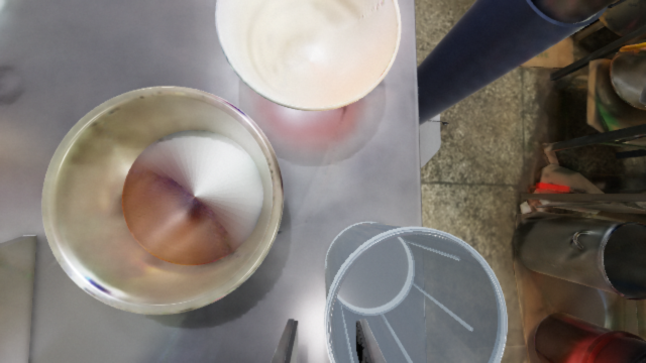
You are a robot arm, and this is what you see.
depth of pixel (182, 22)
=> I'd say 322mm.
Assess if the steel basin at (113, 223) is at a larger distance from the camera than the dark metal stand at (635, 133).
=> No.
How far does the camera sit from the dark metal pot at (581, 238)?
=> I'd estimate 913mm.
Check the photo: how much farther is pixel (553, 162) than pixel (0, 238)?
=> That's about 916mm.
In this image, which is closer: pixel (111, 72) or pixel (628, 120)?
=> Pixel (111, 72).
